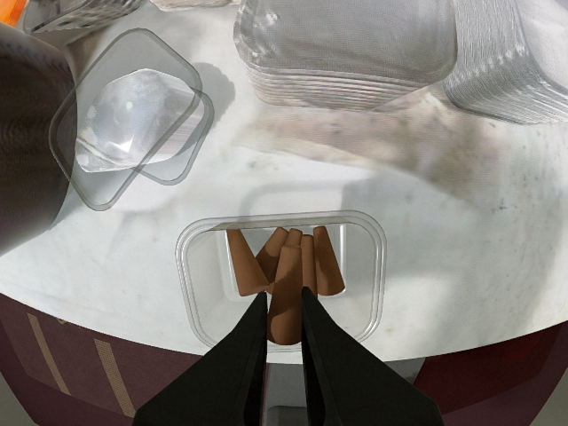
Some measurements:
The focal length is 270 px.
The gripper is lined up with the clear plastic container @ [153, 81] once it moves 60mm to the left and 90mm up.
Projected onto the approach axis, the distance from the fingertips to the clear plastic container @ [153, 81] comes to 38mm.
